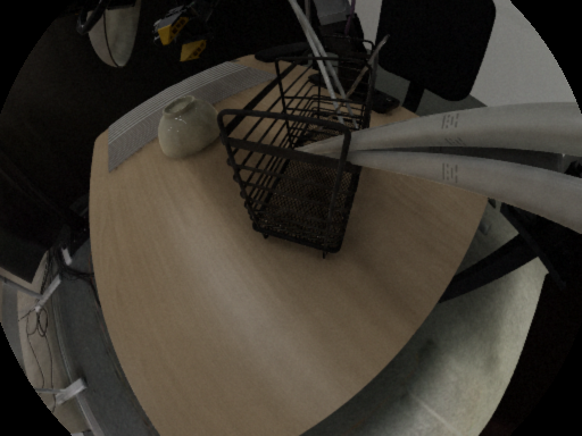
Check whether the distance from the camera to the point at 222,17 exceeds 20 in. Yes
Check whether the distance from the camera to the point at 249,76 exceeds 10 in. Yes
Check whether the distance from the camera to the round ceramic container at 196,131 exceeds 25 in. No
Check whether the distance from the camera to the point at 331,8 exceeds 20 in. No
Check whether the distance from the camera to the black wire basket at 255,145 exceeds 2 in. Yes
